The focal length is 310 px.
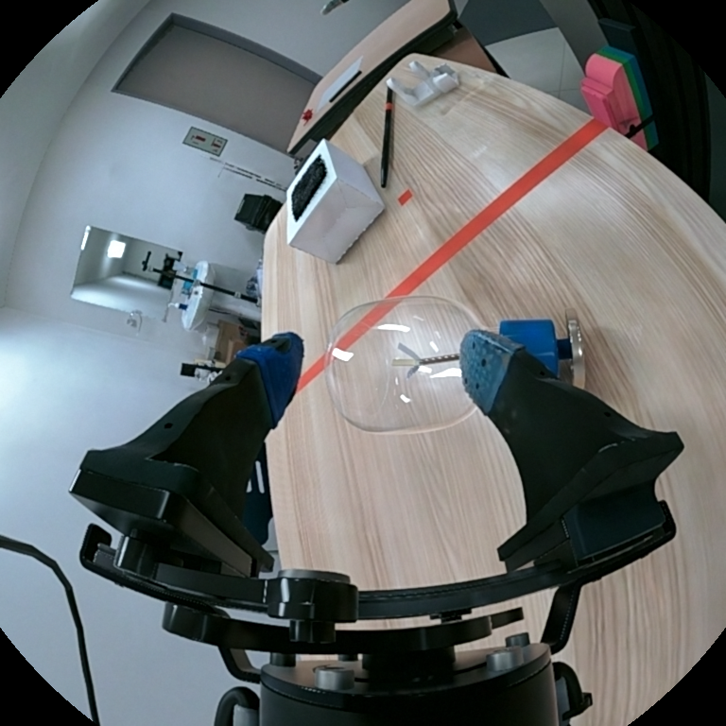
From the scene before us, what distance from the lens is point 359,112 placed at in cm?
50.4

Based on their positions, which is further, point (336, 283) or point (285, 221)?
point (285, 221)

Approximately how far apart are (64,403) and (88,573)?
36.64 inches

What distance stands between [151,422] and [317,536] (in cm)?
131.3

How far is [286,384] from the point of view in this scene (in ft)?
0.341

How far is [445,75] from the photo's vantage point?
0.894 ft

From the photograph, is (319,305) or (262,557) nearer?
(262,557)

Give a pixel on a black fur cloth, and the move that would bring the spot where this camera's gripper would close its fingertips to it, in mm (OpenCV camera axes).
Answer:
[309,183], offset (-78, -224, 233)

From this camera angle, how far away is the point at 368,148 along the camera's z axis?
1.413 feet

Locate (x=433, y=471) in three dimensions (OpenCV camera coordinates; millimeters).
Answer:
(56, 87, 233)

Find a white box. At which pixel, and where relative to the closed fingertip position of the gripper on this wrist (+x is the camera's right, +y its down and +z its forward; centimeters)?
[353, 213], offset (-2.0, -17.5, 23.2)

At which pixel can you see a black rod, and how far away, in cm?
(386, 144), 37.1 cm

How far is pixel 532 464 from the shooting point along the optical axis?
84 mm

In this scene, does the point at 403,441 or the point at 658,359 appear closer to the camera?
the point at 658,359

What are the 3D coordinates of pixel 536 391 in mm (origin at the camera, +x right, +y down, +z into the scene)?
(51, 8, 81)

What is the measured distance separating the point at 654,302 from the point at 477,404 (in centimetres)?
14.2

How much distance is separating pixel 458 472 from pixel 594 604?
143mm

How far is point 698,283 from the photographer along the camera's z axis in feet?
0.328

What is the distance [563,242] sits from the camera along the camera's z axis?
178mm

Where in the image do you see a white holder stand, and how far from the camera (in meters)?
(435, 82), 0.289 meters

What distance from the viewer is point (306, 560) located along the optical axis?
342 mm
